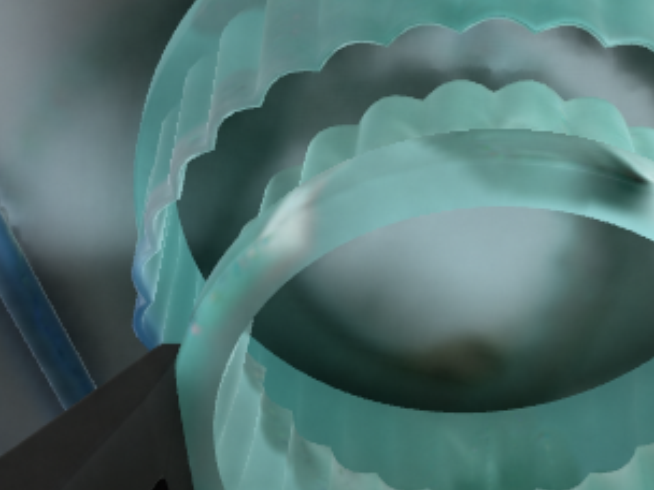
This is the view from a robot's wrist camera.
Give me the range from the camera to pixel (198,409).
about 12.5 cm
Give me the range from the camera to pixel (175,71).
about 15.3 cm
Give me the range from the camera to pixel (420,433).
about 18.6 cm
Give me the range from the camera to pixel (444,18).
about 12.1 cm
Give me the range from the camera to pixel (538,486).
about 17.1 cm
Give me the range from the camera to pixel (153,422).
about 11.4 cm
